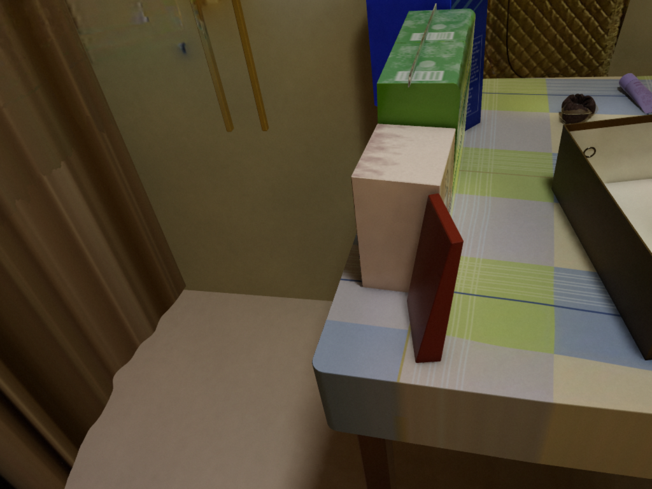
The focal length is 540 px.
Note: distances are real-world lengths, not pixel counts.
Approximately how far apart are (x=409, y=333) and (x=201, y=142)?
3.112 feet

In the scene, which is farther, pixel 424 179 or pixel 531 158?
pixel 531 158

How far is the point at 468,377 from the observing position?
25.13 inches

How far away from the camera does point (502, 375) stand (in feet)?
2.081

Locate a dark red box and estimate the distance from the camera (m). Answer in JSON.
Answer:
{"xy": [428, 277], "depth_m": 0.622}

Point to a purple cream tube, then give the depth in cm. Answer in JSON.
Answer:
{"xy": [644, 99], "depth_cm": 102.6}

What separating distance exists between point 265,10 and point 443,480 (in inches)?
44.99

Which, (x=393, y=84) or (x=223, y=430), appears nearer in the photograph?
(x=393, y=84)

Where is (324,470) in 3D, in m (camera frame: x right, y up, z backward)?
(-0.004, -0.558, -1.336)

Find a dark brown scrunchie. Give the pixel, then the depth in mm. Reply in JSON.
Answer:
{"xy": [582, 112], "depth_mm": 990}

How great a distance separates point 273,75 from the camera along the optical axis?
1.267 m

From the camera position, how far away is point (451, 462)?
4.299 ft

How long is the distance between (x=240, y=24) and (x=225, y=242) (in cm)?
70.1

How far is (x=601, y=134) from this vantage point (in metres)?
0.813

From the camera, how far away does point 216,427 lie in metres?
1.467

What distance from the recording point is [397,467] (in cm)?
131.8

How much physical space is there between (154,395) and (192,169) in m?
0.662

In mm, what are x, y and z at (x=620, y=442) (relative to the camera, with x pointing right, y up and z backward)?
(338, -227, -623)

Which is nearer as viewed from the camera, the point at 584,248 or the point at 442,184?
the point at 442,184

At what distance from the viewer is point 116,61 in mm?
1335
